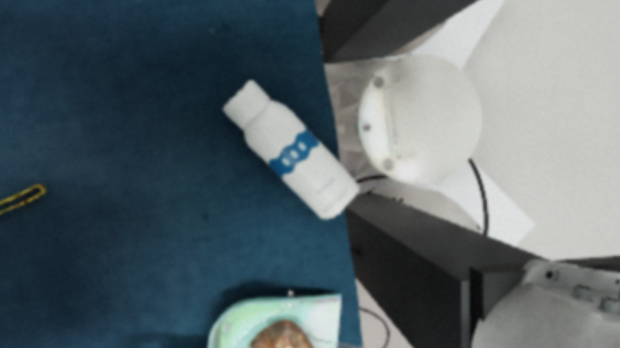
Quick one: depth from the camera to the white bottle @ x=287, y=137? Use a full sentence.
The z-distance from the camera to the white bottle @ x=287, y=137 is 34.5 cm.

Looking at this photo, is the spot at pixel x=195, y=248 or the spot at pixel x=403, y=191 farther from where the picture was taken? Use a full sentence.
Of the spot at pixel x=195, y=248 and the spot at pixel x=403, y=191, the more distant from the viewpoint is the spot at pixel x=403, y=191.

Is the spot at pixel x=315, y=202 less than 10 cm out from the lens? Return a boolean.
false

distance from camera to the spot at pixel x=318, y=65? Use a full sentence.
The spot at pixel x=318, y=65 appears at a camera distance of 39.0 cm.

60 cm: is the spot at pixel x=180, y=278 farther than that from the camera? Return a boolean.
false

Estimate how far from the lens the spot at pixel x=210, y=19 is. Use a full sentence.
The scene depth at the spot at pixel x=210, y=19 is 37.0 cm.

